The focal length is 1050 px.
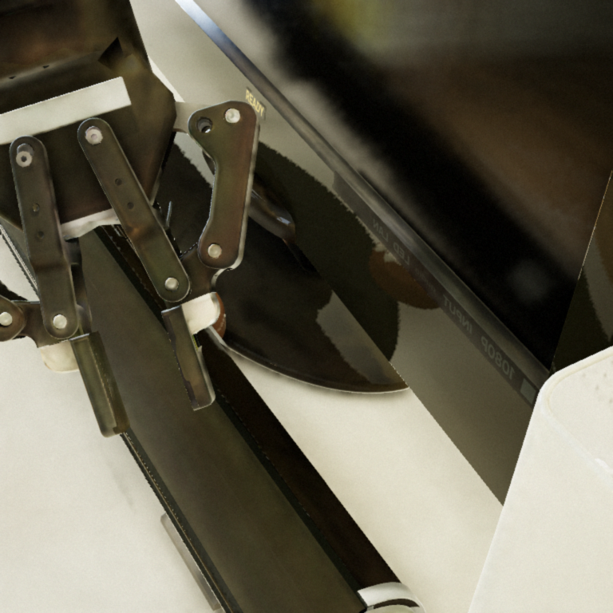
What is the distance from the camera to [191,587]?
52.4 centimetres

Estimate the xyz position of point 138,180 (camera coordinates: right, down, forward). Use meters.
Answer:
(-0.059, -0.044, 0.365)

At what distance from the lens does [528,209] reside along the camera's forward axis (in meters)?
0.489

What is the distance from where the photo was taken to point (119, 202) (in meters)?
0.360

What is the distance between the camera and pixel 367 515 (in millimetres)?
580

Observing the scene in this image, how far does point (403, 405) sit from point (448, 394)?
99 mm

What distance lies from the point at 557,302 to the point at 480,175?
8.0 cm

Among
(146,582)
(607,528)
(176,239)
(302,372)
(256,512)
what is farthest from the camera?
(176,239)

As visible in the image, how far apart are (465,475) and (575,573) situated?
0.810 feet

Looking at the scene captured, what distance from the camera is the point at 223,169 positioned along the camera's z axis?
0.364 m

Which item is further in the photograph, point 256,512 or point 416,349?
point 416,349

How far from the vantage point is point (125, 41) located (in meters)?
0.361

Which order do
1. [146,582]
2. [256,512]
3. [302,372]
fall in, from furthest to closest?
[302,372] > [146,582] > [256,512]

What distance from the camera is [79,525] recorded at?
54.8 centimetres

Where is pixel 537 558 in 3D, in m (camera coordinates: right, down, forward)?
(0.086, 0.094, 0.389)

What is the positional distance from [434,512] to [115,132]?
0.316 meters

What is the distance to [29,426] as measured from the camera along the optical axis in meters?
0.605

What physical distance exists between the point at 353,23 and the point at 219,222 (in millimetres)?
286

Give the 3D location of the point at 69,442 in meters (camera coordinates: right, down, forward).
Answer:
(-0.135, 0.078, 0.598)

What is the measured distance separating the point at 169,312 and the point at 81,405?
277mm

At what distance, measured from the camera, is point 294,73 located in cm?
69.4

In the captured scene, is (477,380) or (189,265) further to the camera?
(477,380)

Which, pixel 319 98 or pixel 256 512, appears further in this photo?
pixel 319 98
